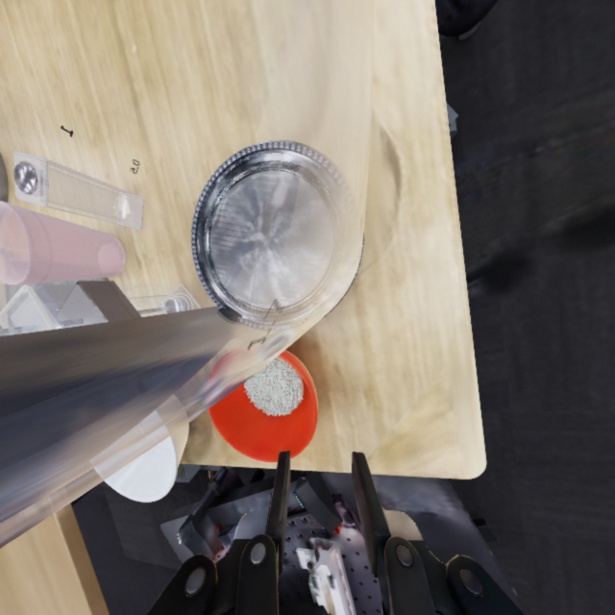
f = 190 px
[request] How far is pixel [392, 164] from me, looking through this camera, in inches? Use a full sentence.
[reply] Pixel [392, 164] sits 6.4 inches from the camera.
[request] How far into the scene is pixel [356, 405], counting from the camera, in inches? Use a full sentence.
[reply] Relative to the camera, pixel [356, 405] sits at a depth of 7.9 inches.
[request] Would you say pixel [555, 89] is behind pixel [438, 366], depth-wise, from the camera's view?
[reply] yes
[request] Report the depth value at pixel [575, 128]. Measure in inches. Use a full sentence.
[reply] Seen from the camera, pixel [575, 128] lies at a depth of 25.8 inches.
[request] Check: pixel [541, 147] nearer than 12 inches to camera?
[reply] no
[request] How far back from the lens is pixel [375, 580], in inches? Use a full sentence.
[reply] The depth of pixel [375, 580] is 11.9 inches.
[request] Checking: how far is pixel [555, 89] from pixel [375, 580], in inches? Tell me briefly.
[reply] Straight-line distance, pixel [555, 89] to pixel [375, 580]: 57.9 inches.
